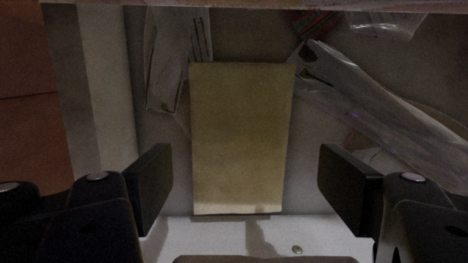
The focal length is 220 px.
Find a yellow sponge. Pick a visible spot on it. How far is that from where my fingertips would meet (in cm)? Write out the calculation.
Where the fingertips would meet: at (245, 159), depth ≈ 11.1 cm
Yellow sponge: at (243, 148), depth ≈ 16.0 cm
Forward = object depth − fingertip depth = 16.0 − 11.1 = 4.9 cm
Right of the fingertips ≈ 0.1 cm
Down from the fingertips ≈ -0.2 cm
Total distance = √(forward² + right² + down²) = √(4.9² + 0.1² + (-0.2)²) = 4.9 cm
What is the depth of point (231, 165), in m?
0.16
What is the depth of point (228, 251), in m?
0.16
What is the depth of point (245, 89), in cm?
14.7
